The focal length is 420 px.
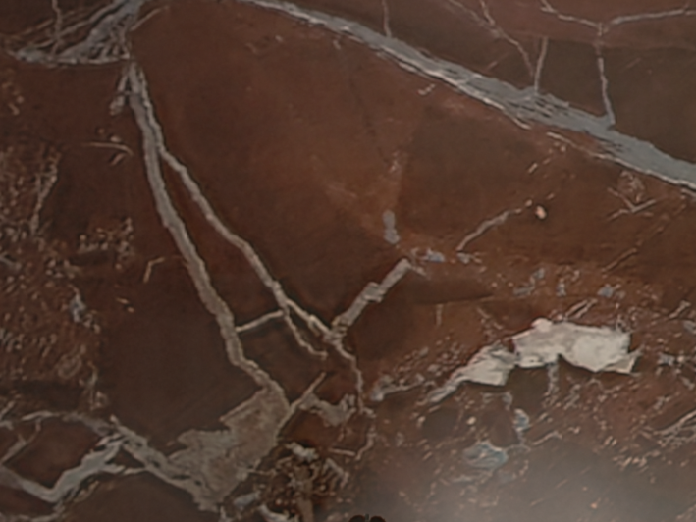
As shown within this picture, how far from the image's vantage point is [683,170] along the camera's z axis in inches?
4.26

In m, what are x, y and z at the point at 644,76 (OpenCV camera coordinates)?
(0.078, -0.047, 0.111)

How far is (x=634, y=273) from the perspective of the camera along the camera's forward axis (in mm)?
106

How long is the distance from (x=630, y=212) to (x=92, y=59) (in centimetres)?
14.3

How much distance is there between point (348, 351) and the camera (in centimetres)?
10.7

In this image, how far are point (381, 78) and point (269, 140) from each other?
0.033 m

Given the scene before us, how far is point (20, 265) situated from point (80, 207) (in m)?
0.021

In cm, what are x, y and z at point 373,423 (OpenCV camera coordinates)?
(0.7, 4.3, 10.4)

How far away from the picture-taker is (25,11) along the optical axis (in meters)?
0.119

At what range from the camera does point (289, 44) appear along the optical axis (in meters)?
0.116

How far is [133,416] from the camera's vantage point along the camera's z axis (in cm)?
10.7

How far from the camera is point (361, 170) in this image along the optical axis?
0.112 m

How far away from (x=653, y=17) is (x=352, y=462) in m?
0.140

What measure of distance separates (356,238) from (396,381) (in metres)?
0.038

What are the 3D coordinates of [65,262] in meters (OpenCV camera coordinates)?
(-0.070, 0.002, 0.112)

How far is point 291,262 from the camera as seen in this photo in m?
0.110

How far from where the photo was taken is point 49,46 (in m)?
0.118

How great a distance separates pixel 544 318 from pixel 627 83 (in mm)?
65
